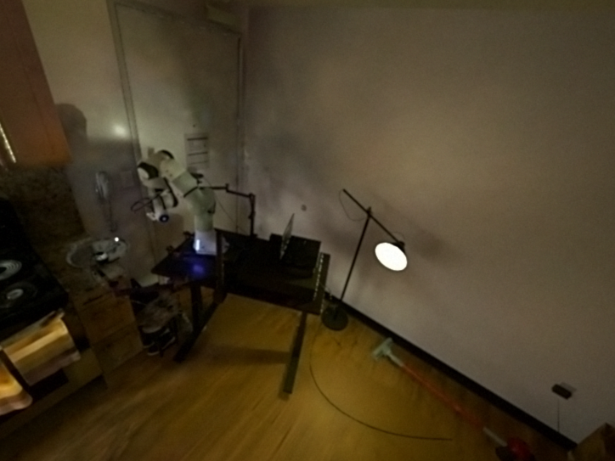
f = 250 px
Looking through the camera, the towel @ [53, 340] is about 4 ft away.
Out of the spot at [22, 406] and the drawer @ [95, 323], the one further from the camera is the drawer @ [95, 323].
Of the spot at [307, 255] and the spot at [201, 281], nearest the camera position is the spot at [201, 281].
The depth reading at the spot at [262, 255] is 5 ft.
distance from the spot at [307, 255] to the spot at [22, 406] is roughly 5 ft
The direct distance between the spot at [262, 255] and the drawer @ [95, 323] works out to 3 ft.
